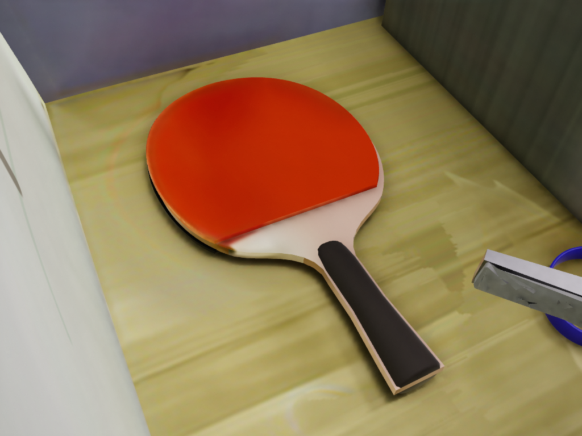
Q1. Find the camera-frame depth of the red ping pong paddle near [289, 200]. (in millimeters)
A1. 400 mm.

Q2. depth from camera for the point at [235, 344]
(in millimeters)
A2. 353 mm.

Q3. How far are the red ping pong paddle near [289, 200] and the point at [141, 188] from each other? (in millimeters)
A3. 101 mm.

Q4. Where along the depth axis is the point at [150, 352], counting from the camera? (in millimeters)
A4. 347 mm.

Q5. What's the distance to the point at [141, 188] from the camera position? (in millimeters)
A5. 421 mm.

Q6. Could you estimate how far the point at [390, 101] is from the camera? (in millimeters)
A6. 491 mm.

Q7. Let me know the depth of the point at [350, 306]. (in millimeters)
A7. 355 mm.

